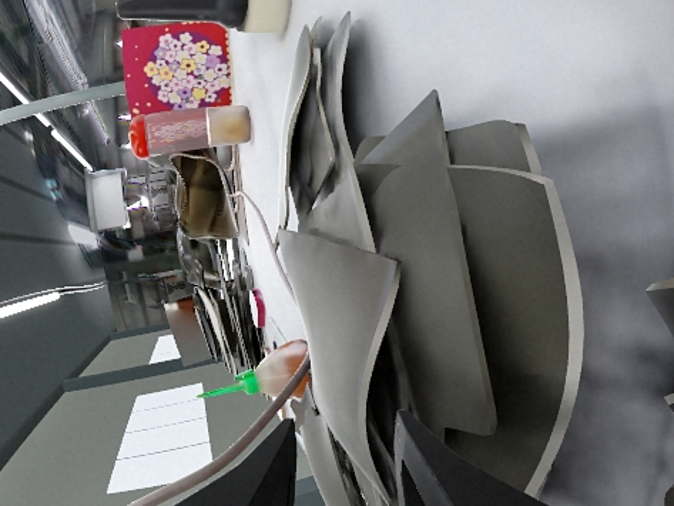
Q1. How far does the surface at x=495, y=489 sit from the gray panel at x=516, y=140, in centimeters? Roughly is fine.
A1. 7 centimeters.

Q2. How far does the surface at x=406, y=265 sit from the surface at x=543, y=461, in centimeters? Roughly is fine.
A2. 8 centimeters.

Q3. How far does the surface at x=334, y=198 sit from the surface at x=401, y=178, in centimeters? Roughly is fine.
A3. 6 centimeters.

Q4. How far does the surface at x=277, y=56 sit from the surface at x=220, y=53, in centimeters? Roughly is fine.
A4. 35 centimeters.

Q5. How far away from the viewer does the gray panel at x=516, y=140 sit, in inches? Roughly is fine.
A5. 3 inches.

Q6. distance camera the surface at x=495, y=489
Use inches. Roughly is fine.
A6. 2 inches.

